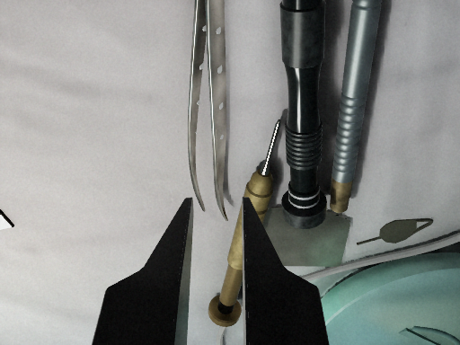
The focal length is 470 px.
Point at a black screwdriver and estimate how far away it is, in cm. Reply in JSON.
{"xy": [306, 142], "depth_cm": 15.5}
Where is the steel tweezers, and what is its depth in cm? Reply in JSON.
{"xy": [215, 14], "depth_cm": 13.4}
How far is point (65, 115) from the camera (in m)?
0.16
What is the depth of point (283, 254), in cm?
21.3
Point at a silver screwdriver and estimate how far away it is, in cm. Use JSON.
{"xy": [344, 147], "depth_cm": 16.4}
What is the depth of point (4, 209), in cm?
19.6
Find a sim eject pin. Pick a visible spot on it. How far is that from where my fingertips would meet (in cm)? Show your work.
Where the fingertips would meet: at (217, 197), depth ≈ 11.5 cm
Sim eject pin: at (406, 228), depth ≈ 20.3 cm
Forward = object depth − fingertip depth = 20.3 − 11.5 = 8.8 cm
Right of the fingertips ≈ 7.9 cm
Down from the fingertips ≈ 1.8 cm
Distance = √(forward² + right² + down²) = √(8.8² + 7.9² + 1.8²) = 12.0 cm
